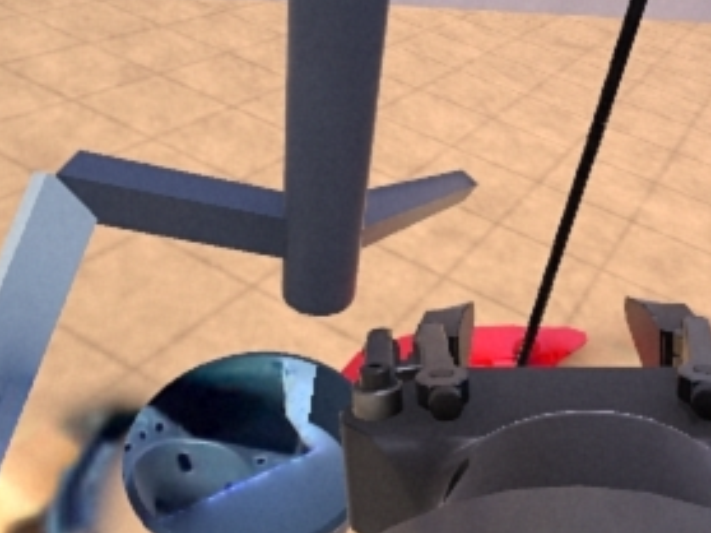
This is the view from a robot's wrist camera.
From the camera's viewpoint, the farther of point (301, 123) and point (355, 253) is point (355, 253).
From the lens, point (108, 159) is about 824 mm away.
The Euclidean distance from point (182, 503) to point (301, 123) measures 509 mm.
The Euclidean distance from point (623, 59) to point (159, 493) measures 817 mm.
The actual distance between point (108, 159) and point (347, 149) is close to 310 mm.
